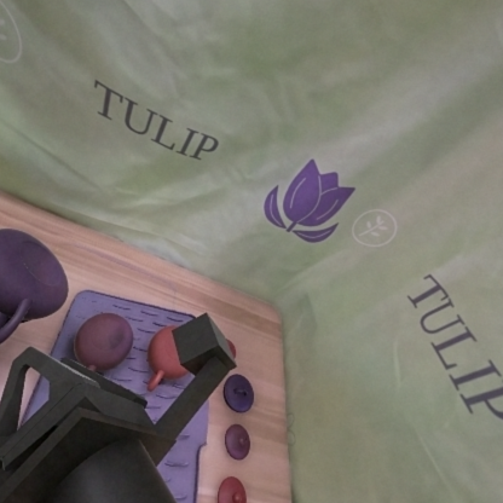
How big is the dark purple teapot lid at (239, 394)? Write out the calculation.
True size ≈ 5.9 cm
Edges: (226, 381), (251, 406)
Size in the image = sqrt((251 - 226)^2 + (406 - 381)^2) = 35 px
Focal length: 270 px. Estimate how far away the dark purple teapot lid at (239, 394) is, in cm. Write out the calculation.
Distance = focal length * true size / size in the image = 270 * 5.9 / 35 = 45.5 cm
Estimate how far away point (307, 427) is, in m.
0.453
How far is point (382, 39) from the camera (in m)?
0.324
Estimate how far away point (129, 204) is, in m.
0.511
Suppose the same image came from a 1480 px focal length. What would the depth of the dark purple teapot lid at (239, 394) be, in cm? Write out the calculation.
Distance = focal length * true size / size in the image = 1480 * 5.9 / 35 = 249.5 cm
